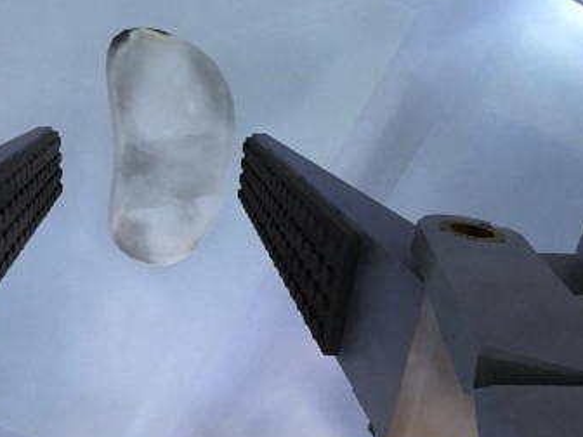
What's the z-distance of the surface at (278, 252) from the camera?
=> 9.4 centimeters.
how far is it the surface at (160, 151) to the surface at (309, 316)
=> 8.1 centimeters.
I want to know how far the surface at (387, 228) is from the camera.
=> 6.7 centimeters.
Which lies at a shorter distance from the camera: the surface at (127, 84) or the surface at (311, 219)?
=> The surface at (311, 219).
What's the z-distance of the surface at (160, 151) from the camera?
=> 13.0 centimeters.
What's the distance to the surface at (309, 316) from the camera position?
=> 7.4 centimeters.
Checking: how far is the surface at (124, 174) from my camera right now?
=> 13.2 centimeters.
